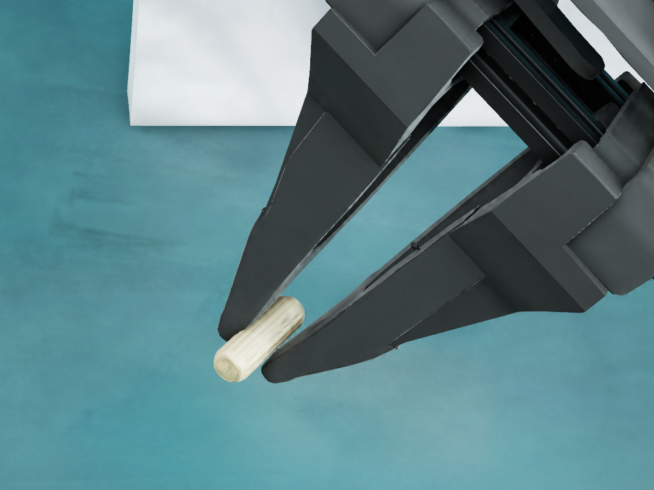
Q1. What's the depth to the light wooden rod @ x=263, y=334?
A) 64 cm
B) 35 cm
A1. B

Q2. What's the depth to the spot at x=22, y=228?
A) 72 cm
B) 49 cm
C) 23 cm
D) 33 cm
A2. B

Q3. Which is the more distant of the spot at x=581, y=92 and the spot at x=222, y=59?
A) the spot at x=222, y=59
B) the spot at x=581, y=92
A3. A

Q4. I want to know how far the spot at x=535, y=296 is from the camera.
A) 31 cm
B) 53 cm
A4. A

Q5. What is the distance between the camera and the spot at x=76, y=53?
A) 28 cm
B) 15 cm
C) 54 cm
A5. C

Q6. what is distance of the spot at x=140, y=184 to the camera
A) 31 cm
B) 19 cm
C) 51 cm
D) 12 cm
A6. C

Q7. i need the depth for the spot at x=598, y=297
A) 99 cm
B) 55 cm
C) 30 cm
D) 17 cm
A7. C

